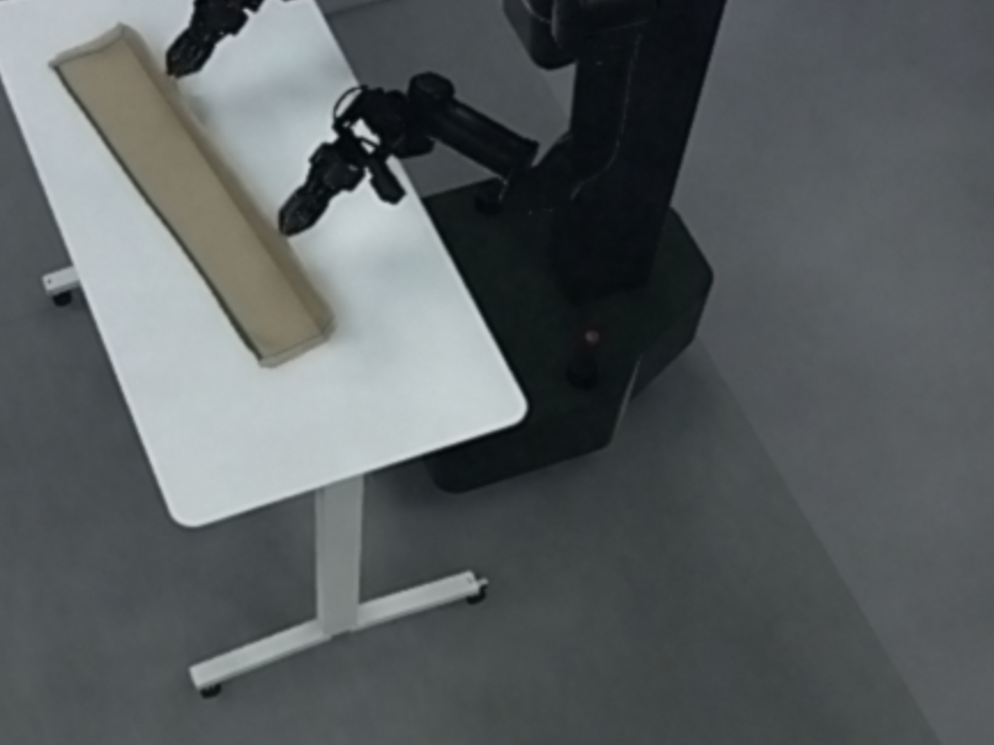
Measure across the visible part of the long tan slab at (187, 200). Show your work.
Physical size ≈ 15.7 cm
Endpoints: (160, 220), (234, 168)
Size in the image = √((234 − 160)² + (220 − 168)²) = 90 px
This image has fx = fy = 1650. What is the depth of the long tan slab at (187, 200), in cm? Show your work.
Distance = focal length × physical size ÷ size in the image = 1650 × 15.7 ÷ 90 = 287.8 cm
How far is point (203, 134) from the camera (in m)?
2.877
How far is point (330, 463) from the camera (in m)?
2.593
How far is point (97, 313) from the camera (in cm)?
271.7
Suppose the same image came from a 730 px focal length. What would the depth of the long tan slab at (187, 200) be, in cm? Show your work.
Distance = focal length × physical size ÷ size in the image = 730 × 15.7 ÷ 90 = 127.3 cm
